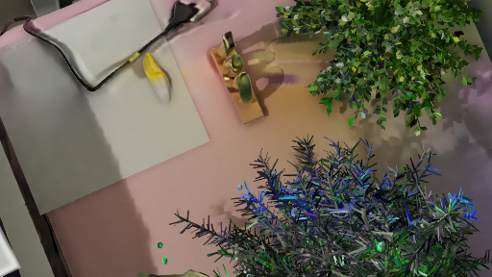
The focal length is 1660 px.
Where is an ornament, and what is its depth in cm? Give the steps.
Pixel: (246, 108)
Endpoints: (221, 44), (251, 121)
Apparent span = √((251 - 221)² + (121 - 44)²) = 83 px
True span ≈ 10.1 cm
Distance = focal length × true span / apparent span = 1660 × 10.1 / 83 = 202.0 cm
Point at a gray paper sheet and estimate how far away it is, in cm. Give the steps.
Pixel: (41, 121)
Endpoints: (8, 136), (176, 63)
Apparent span = √((176 - 8)² + (136 - 63)²) = 183 px
True span ≈ 22.0 cm
Distance = focal length × true span / apparent span = 1660 × 22.0 / 183 = 199.6 cm
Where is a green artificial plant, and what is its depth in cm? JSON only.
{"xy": [388, 18], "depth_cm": 204.0}
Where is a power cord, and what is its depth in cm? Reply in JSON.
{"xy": [190, 12], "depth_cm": 204.8}
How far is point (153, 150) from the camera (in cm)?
202.2
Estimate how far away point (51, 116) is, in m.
2.012
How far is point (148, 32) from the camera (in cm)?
205.0
